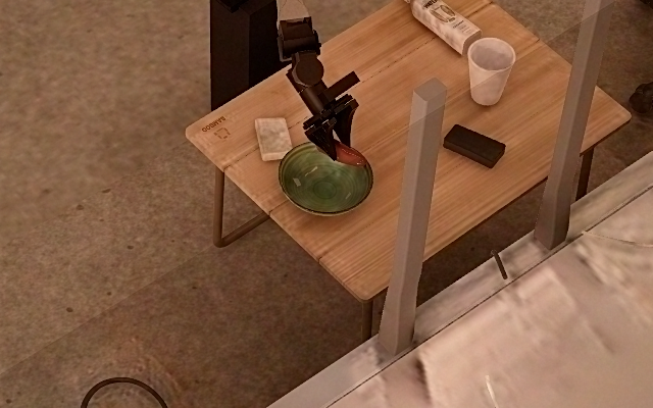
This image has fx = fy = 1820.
The direct distance between the white rectangular block at column 272, row 131 and the spot at column 405, row 18 works out to 0.48 m.
The z-distance from the camera to the white rectangular block at column 272, row 131 is 3.90 m.
Seen from the camera, the spot at column 505, row 44 lies at a depth of 3.94 m.
The distance between the camera and the spot at column 405, row 18 comes out to 4.16 m.
The camera is separated from the spot at column 241, row 111 by 3.96 m.
